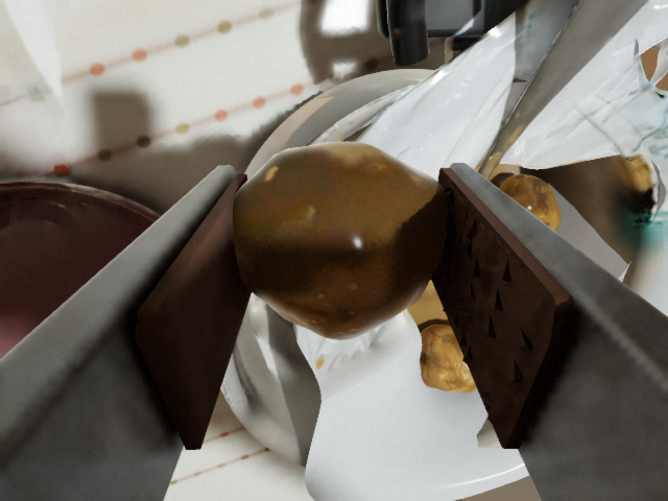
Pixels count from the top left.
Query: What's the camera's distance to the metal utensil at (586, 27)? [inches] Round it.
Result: around 4 inches
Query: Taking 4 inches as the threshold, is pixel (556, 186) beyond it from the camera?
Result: yep
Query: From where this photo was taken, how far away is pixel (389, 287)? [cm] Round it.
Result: around 7 centimetres
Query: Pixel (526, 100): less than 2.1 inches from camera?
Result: nope
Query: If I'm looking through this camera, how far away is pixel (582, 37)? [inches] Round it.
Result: around 4 inches
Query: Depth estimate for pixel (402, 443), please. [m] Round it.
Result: around 0.21 metres
